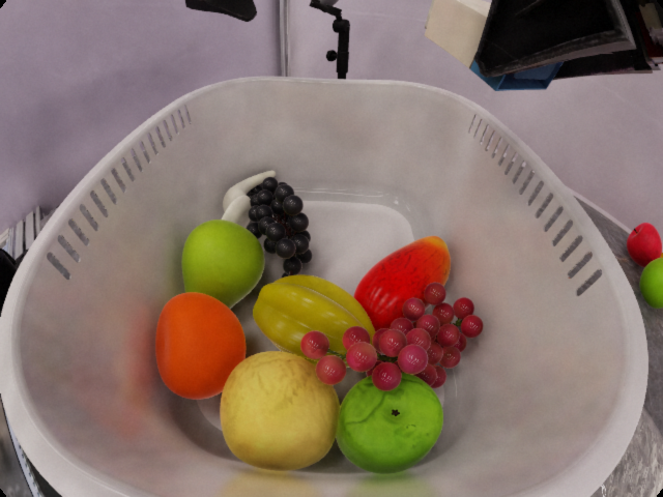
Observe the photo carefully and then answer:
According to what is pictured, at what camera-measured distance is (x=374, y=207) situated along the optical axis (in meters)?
0.33

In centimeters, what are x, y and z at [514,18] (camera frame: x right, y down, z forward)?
(7.6, -9.6, 7.1)

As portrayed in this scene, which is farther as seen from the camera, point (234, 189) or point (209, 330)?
point (234, 189)

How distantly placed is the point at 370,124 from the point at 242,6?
18.3cm

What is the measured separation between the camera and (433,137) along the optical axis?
0.875 ft

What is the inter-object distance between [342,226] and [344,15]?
0.59m

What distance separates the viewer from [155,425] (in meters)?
0.12

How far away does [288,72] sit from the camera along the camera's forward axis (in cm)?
71.7

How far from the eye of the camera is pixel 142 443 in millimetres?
86

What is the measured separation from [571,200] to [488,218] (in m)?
0.08

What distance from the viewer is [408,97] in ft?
0.85

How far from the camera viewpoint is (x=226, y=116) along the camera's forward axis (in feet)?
0.84

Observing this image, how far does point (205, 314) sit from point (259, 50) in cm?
74.0

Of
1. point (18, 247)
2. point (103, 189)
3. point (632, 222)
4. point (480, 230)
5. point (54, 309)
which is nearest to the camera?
point (54, 309)

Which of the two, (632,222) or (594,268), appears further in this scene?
(632,222)

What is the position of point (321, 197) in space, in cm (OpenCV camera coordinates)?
(-1.2, -6.3, 34.3)

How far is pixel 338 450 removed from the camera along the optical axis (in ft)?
0.52

